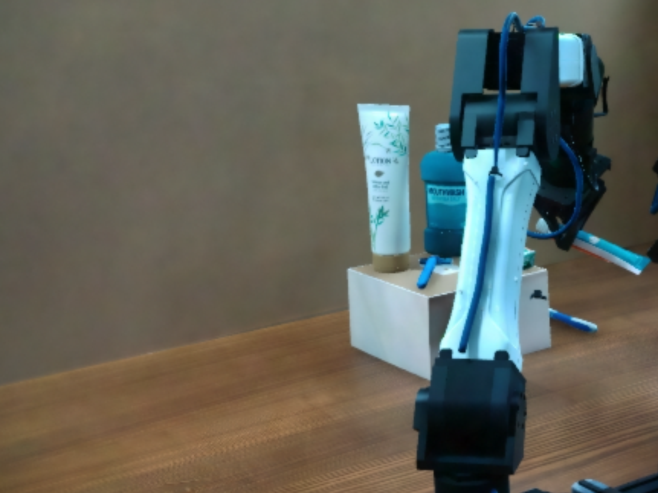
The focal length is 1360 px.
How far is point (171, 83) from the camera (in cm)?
173.0
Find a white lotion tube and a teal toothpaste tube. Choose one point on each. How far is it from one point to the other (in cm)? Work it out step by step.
White lotion tube: at (383, 209), depth ≈ 169.7 cm
Teal toothpaste tube: at (600, 248), depth ≈ 160.4 cm
Difference across the image ≈ 26.7 cm
Depth difference = 169.7 - 160.4 = 9.3 cm
Straight-line distance = √(difference across the image² + depth difference²) = √(26.7² + 9.3²) = 28.3 cm
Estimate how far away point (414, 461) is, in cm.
138.1
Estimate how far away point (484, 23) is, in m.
1.999
